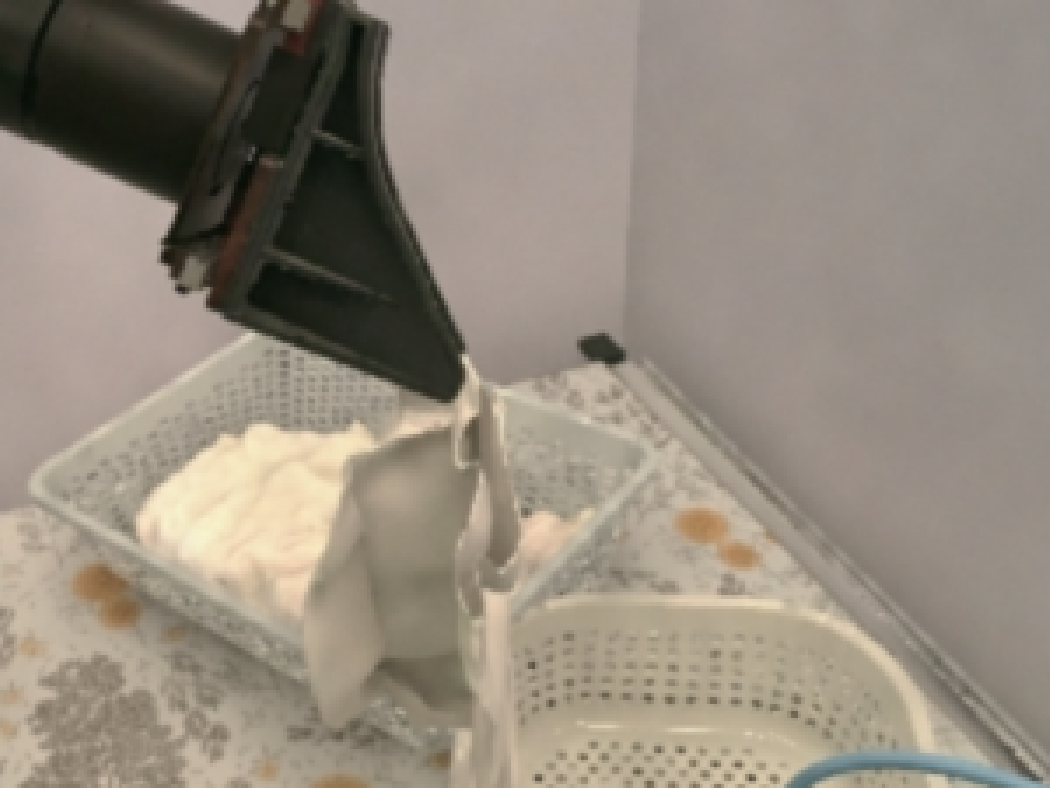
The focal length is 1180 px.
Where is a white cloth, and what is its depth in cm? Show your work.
Pixel: (432, 586)
Edge pixels: (301, 616), (511, 616)
Size in the image = 511 - 301 = 210 px
True size ≈ 8.0 cm
Depth = focal length × true size / size in the image = 1180 × 8.0 / 210 = 45.0 cm
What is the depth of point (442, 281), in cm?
102.6
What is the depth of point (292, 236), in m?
0.372
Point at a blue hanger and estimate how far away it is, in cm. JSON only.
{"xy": [883, 758], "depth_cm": 22.6}
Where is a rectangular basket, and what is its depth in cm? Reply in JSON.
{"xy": [71, 464], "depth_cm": 84.8}
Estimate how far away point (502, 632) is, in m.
0.444
